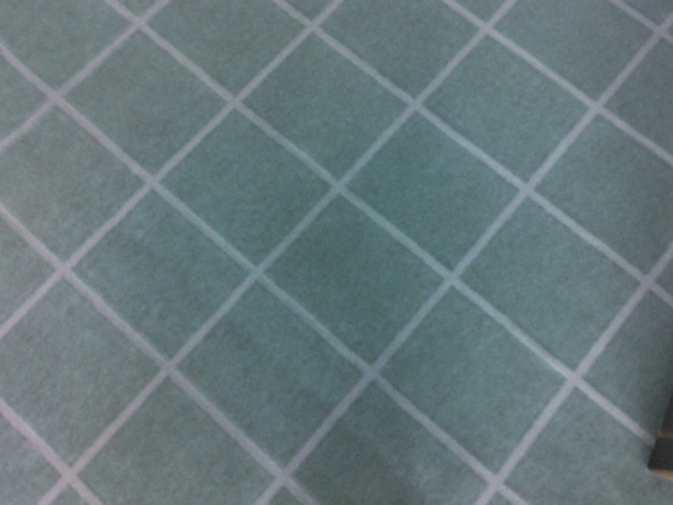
what is distance of point column 664, row 68 to the camera
21.7 cm

what is distance of point column 18, row 493 to the camera
18.7 cm

what is distance of point column 659, row 78 to the camera
21.6 cm

what is distance of point column 469, row 142 to the camera
21.2 cm

what is distance of point column 87, row 255 to the camera
20.5 cm

what is distance of point column 5, row 210 to the camera
21.0 cm

